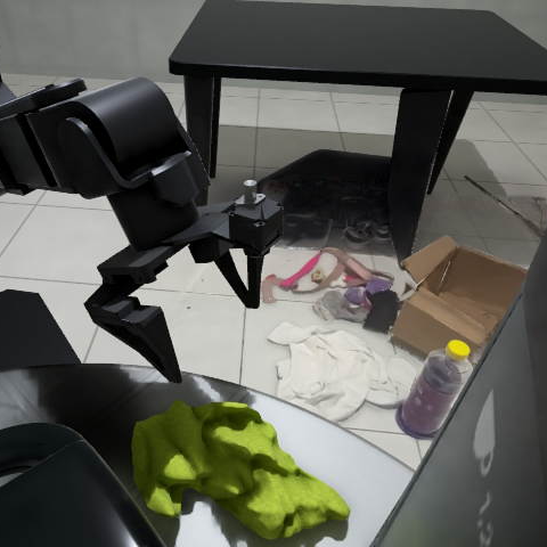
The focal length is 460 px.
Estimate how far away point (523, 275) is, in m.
1.393
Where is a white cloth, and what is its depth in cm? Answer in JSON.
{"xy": [331, 364], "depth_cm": 132.7}
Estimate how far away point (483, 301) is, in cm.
151.5
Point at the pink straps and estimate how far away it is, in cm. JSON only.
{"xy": [336, 252], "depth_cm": 173.4}
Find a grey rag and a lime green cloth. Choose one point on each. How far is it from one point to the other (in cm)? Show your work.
Grey rag: at (331, 307), depth: about 149.2 cm
Lime green cloth: at (177, 445), depth: about 38.2 cm
Difference across the image: about 41.7 cm
Depth difference = 149.2 - 38.2 = 111.0 cm
Total distance = sqrt(difference across the image^2 + depth difference^2) = sqrt(41.7^2 + 111.0^2) = 118.6 cm
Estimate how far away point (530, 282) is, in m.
0.157
